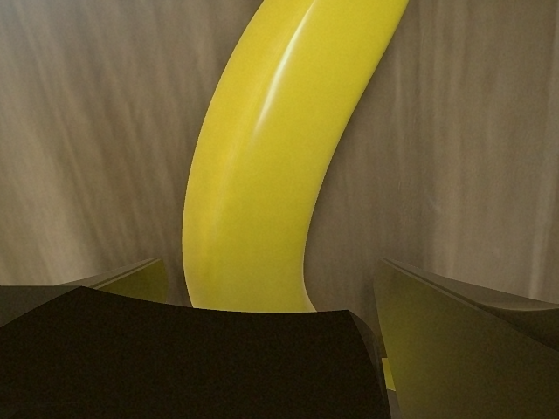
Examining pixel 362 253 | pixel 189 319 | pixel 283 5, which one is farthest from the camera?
pixel 362 253

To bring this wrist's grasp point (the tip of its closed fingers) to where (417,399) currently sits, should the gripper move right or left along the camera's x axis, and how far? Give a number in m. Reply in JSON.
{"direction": "right", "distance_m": 0.031}

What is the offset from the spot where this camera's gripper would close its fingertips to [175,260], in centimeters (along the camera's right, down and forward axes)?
(-3.1, -0.1, 2.1)

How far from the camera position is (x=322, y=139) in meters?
0.121

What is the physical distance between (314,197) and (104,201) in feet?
0.207

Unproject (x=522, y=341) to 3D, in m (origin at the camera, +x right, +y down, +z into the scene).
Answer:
(0.029, 0.016, 0.060)

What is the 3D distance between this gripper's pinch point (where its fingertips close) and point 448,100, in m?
0.083

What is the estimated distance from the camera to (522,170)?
0.185 meters

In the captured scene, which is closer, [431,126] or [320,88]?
[320,88]

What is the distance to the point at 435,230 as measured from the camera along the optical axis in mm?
185

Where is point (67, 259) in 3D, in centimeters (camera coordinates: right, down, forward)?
(-6.4, 1.5, 15.1)

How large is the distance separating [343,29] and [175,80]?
0.166ft

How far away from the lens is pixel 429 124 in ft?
0.548

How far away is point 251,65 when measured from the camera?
11.7 centimetres

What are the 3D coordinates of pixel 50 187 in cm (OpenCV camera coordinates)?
(-6.4, -0.6, 14.1)

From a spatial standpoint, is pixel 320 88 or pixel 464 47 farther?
pixel 464 47

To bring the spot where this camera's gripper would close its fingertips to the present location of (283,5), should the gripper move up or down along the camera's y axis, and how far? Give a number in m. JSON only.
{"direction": "up", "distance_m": 0.064}

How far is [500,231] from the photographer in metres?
0.194

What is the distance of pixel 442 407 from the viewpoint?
0.292 ft

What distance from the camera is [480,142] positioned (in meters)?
0.175

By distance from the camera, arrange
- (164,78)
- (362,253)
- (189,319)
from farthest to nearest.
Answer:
(362,253) → (164,78) → (189,319)

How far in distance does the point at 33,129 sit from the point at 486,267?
16.7cm

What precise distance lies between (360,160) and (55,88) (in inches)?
3.65

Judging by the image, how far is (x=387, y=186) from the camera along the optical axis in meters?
0.172

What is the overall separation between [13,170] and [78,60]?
1.38 inches

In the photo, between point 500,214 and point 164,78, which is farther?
point 500,214
